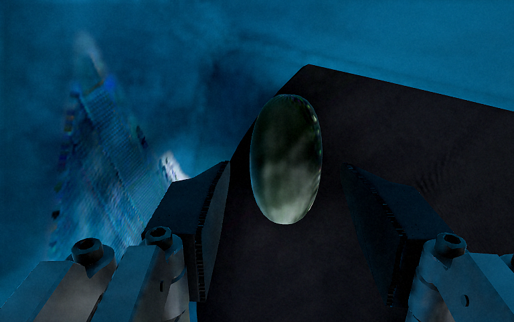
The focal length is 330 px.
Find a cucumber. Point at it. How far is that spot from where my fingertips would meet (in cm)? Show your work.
Where the fingertips would meet: pixel (285, 168), depth: about 13.3 cm
Cucumber: pixel (278, 173), depth: about 12.5 cm
Forward = object depth - fingertip depth = 12.5 - 13.3 = -0.8 cm
Right of the fingertips: about -0.3 cm
Down from the fingertips: about 0.2 cm
Distance = sqrt(forward^2 + right^2 + down^2) = sqrt((-0.8)^2 + (-0.3)^2 + 0.2^2) = 0.9 cm
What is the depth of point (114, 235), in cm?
11.7
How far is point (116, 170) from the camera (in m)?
0.11
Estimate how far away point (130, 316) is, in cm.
4.3
